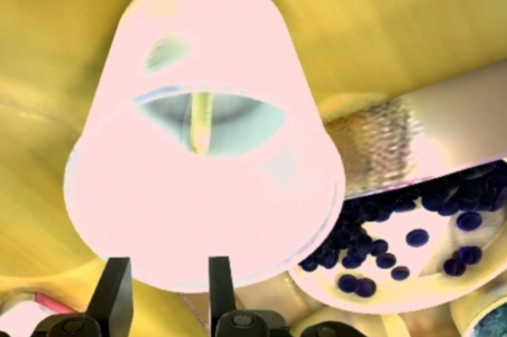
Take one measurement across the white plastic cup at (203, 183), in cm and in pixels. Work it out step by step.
True size ≈ 15.4 cm
Edges: (129, 4), (245, 285)
Size in pixels = √((245 − 129)² + (285 − 4)²) = 304 px
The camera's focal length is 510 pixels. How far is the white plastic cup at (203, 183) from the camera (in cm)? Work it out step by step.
Distance = focal length × true size ÷ size in pixels = 510 × 15.4 ÷ 304 = 25.8 cm
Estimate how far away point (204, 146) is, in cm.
31.3
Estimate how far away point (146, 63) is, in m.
0.202
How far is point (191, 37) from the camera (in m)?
0.211
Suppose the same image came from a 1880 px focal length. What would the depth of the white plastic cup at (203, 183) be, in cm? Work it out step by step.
Distance = focal length × true size ÷ size in pixels = 1880 × 15.4 ÷ 304 = 95.2 cm
